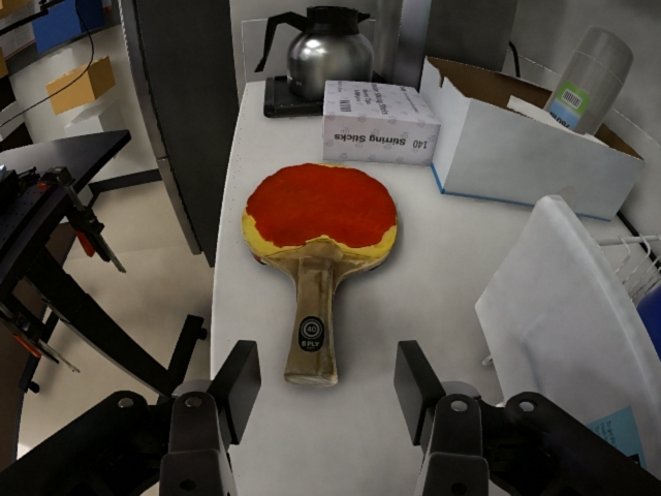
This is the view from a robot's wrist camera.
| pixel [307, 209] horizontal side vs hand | left |
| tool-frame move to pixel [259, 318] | left 2.1 in, then down 1.0 in, then forward 3.9 in |
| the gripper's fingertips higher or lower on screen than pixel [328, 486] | higher |
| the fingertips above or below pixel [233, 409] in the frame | above |
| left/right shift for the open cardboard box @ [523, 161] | right 8.4 in |
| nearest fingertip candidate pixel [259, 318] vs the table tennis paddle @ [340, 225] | pixel [259, 318] |
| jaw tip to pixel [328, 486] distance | 4.0 in |
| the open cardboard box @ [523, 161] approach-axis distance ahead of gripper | 7.0 in |
